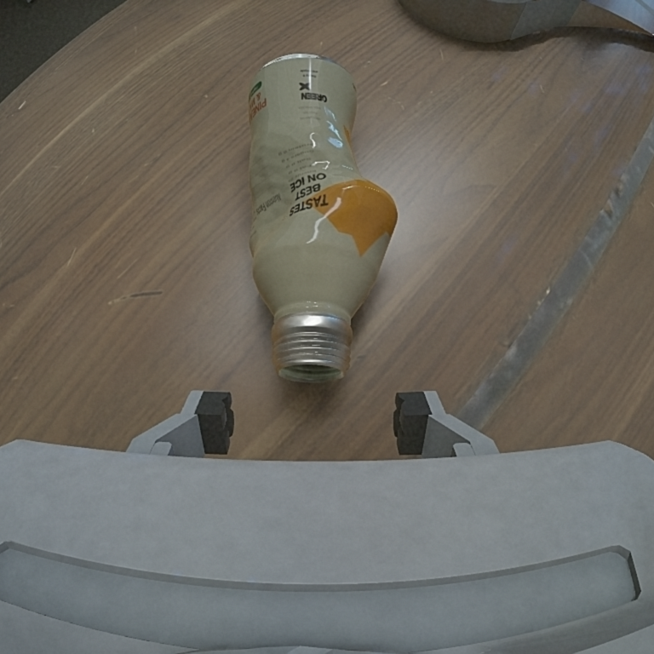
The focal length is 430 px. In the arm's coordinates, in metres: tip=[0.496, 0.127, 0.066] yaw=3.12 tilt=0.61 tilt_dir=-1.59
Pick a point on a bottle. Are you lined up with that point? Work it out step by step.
Bottle: at (342, 234)
Going straight down, the gripper lands at: (315, 406)
Error right in the picture ≈ 0.013 m
Error up in the picture ≈ 0.075 m
Picture right, in the arm's axes = (cos(yaw), sin(yaw)) = (cos(3.12), sin(3.12)) = (-1.000, 0.022)
Picture up, in the arm's axes = (-sin(yaw), cos(yaw)) = (-0.022, -1.000)
Move = error right * picture right + error up * picture up = 0.013 * (-1.000, 0.022) + 0.075 * (-0.022, -1.000) = (-0.015, -0.075) m
Goal = tip + move = (0.496, 0.127) + (-0.015, -0.075) = (0.481, 0.052) m
Distance to move = sqrt((-0.015)^2 + (-0.075)^2) = 0.076 m
Lined up (within 0.02 m)? 0.076 >= 0.02, so no
